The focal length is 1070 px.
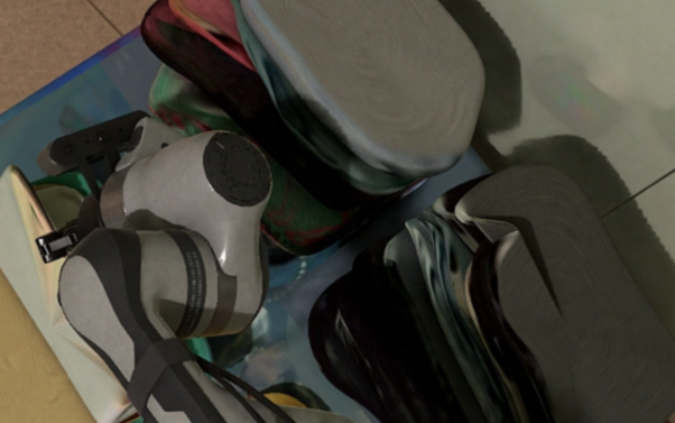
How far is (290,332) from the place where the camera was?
1406mm

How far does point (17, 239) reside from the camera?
48.08 inches

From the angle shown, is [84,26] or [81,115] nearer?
[81,115]

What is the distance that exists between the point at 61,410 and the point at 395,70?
54.3 cm

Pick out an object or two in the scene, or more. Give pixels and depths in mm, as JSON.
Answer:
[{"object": "dark folded trousers", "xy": [456, 394], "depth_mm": 1208}, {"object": "grey-blue folded jeans", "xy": [428, 245], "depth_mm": 1193}]

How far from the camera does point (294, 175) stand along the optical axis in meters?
1.232

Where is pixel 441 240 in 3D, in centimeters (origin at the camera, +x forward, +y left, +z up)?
(117.1, -11.4, -3.2)

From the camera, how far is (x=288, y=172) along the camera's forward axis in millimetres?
1241

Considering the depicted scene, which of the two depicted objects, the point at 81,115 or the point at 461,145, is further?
the point at 81,115

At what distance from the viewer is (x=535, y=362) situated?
44.11 inches

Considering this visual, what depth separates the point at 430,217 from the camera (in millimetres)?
1176

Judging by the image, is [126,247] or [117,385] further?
[117,385]

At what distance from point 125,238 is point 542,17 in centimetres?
59.9

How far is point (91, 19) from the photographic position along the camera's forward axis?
1.929 m

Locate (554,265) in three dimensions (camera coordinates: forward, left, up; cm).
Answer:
(115.6, -23.5, -5.8)

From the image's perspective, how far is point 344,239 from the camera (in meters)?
1.416

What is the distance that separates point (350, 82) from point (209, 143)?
26.9 cm

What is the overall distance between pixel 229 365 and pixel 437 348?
31.8 centimetres
